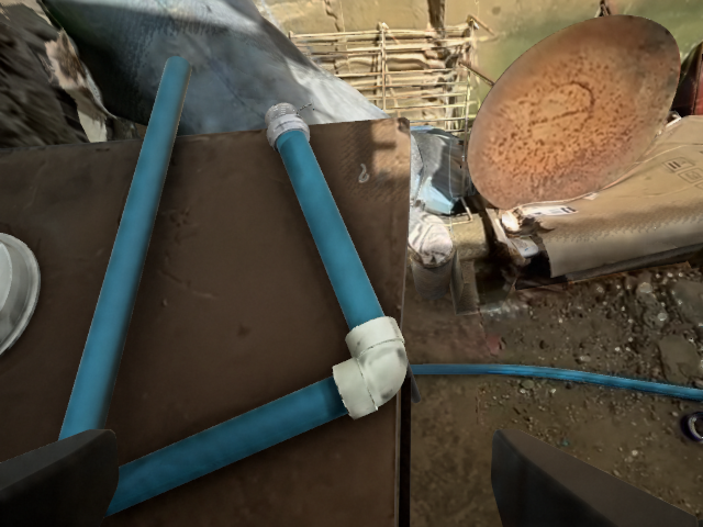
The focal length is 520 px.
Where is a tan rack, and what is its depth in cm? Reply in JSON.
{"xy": [383, 59], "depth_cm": 97.1}
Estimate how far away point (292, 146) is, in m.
0.346
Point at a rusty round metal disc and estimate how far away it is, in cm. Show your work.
Position in the image: (581, 69)
Opposite edges: (466, 150), (681, 65)
Size in the image = sqrt((681 - 466)^2 + (150 - 65)^2) = 231 px
Real size: about 38.6 cm
Distance from the camera = focal length * real size / size in the image = 520 * 38.6 / 231 = 86.9 cm
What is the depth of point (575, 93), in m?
0.926
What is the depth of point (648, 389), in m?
1.068
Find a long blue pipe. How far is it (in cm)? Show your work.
Position in the image: (102, 349)
Opposite edges: (113, 246), (145, 255)
Size in the image = sqrt((145 - 113)^2 + (255 - 246)^2) = 33 px
Real size: about 2.0 cm
Distance from the camera = focal length * real size / size in the image = 520 * 2.0 / 33 = 31.5 cm
